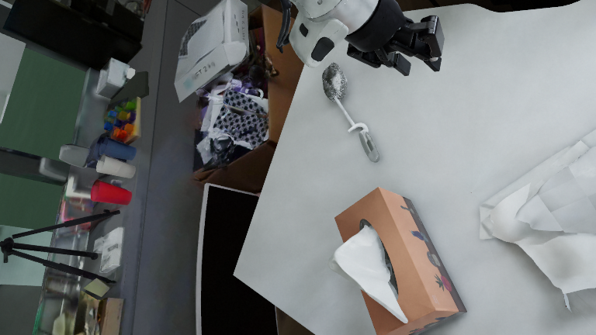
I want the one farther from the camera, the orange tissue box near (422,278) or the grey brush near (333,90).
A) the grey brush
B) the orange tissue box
A) the grey brush
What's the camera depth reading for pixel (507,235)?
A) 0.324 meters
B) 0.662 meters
B) 0.662 meters
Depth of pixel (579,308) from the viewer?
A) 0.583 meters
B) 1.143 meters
A) 0.583 meters
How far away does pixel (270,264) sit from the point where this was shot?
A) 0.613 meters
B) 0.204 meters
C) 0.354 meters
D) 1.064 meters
D) 1.064 meters
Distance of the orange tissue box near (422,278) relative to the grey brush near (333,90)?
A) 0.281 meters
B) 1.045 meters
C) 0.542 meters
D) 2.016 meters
C) 0.542 meters
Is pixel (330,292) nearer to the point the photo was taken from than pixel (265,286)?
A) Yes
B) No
A) Yes
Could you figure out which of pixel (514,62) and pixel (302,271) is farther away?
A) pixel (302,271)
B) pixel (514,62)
A) pixel (302,271)
